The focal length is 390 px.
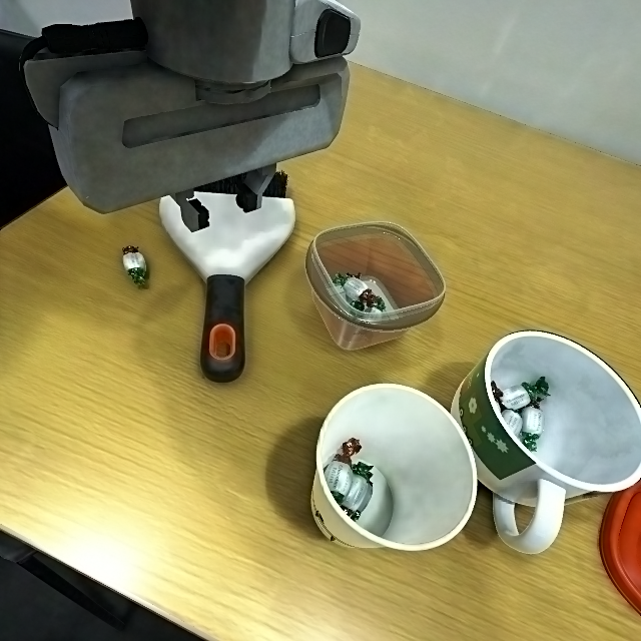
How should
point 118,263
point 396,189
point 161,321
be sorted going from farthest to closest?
point 396,189, point 118,263, point 161,321

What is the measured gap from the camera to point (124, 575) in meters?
0.25

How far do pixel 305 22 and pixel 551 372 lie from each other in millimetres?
315

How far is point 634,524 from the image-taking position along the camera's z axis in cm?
31.6

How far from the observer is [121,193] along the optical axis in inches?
9.16

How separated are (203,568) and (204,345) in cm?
16.0

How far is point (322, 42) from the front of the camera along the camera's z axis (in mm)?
232

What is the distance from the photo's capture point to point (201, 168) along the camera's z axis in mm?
258

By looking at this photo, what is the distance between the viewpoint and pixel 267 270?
1.381 ft

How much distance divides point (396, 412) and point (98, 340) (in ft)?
0.85

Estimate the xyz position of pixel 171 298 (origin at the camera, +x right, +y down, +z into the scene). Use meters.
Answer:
(-0.143, -0.021, 0.377)

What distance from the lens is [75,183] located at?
0.22m

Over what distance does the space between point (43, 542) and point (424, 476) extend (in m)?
0.25

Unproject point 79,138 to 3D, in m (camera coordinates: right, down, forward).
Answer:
(-0.122, -0.092, 0.198)

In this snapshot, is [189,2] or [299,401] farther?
[299,401]

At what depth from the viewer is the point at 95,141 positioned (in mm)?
203

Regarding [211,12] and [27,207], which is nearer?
[211,12]
